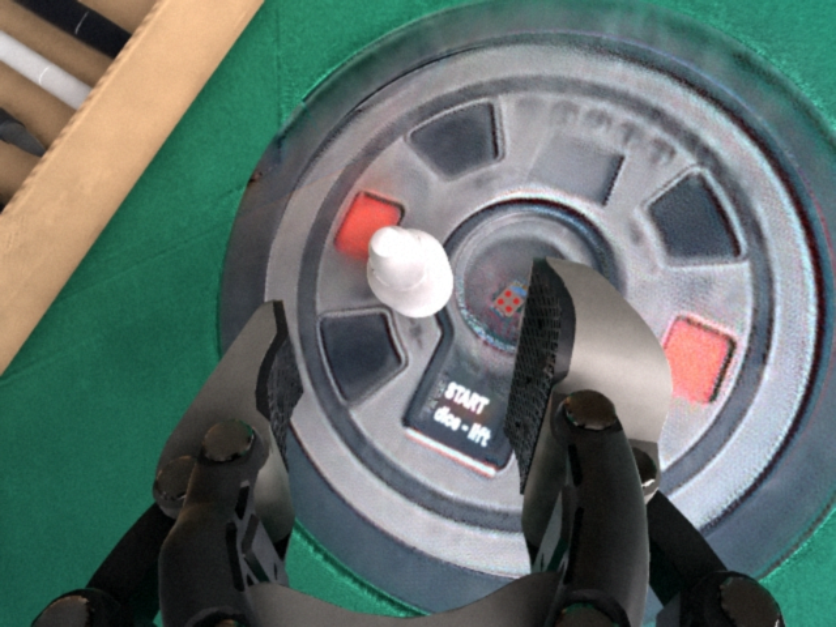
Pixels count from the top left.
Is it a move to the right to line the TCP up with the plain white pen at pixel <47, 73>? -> Nope.
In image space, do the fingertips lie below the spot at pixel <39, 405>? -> Nope.
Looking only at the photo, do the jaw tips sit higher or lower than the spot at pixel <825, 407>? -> Higher.
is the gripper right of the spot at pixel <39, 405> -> Yep.
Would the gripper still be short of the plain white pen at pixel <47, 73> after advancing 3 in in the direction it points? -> Yep.
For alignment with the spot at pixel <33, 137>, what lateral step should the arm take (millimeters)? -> 159 mm to the left.
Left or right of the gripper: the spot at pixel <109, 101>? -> Left.
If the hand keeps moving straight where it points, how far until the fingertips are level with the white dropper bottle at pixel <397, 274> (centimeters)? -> Approximately 0.6 cm.
